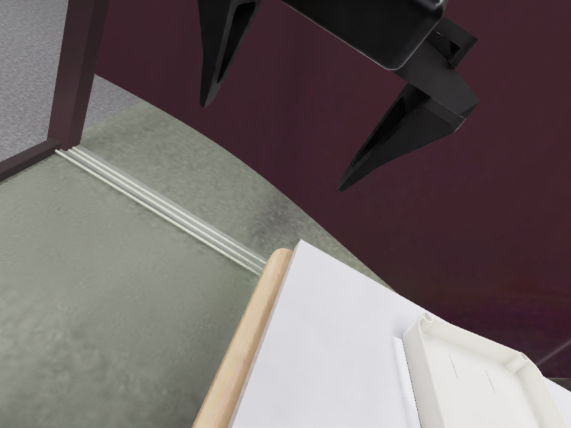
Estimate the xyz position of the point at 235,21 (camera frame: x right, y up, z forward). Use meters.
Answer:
(-0.027, 0.105, 0.225)

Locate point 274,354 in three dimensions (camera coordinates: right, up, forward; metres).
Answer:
(-0.011, -0.145, 0.423)

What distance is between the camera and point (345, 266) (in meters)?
0.60

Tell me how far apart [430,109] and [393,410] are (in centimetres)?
36.8

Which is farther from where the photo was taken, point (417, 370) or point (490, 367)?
point (490, 367)

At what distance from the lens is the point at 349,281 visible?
57.3 cm

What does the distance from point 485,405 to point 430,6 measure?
0.53m

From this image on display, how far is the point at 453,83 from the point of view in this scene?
0.18m

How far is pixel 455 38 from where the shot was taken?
167 mm

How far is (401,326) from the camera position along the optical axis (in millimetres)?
552

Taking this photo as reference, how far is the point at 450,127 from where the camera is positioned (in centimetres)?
18.4

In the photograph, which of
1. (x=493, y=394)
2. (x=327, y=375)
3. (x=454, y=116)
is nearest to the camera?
(x=454, y=116)

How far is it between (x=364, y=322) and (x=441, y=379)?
0.364 ft

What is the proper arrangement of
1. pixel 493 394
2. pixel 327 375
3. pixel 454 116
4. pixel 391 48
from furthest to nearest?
pixel 493 394, pixel 327 375, pixel 454 116, pixel 391 48

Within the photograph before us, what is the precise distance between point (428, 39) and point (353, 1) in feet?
0.27

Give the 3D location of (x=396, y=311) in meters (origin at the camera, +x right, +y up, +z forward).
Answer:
(0.154, -0.136, 0.571)

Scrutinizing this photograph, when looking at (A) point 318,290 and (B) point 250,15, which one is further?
(A) point 318,290

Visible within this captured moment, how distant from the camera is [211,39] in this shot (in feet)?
0.64

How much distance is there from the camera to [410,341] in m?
0.51

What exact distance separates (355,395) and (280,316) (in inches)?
4.46

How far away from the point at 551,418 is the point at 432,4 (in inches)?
23.42

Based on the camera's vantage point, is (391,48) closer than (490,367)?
Yes

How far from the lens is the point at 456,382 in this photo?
504 mm
